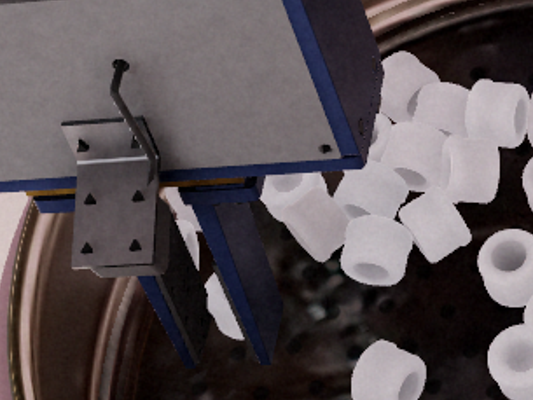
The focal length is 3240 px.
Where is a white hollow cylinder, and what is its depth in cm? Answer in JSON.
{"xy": [385, 241], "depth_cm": 112.8}
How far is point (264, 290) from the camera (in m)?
1.09
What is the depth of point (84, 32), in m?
0.97
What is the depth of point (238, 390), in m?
1.14
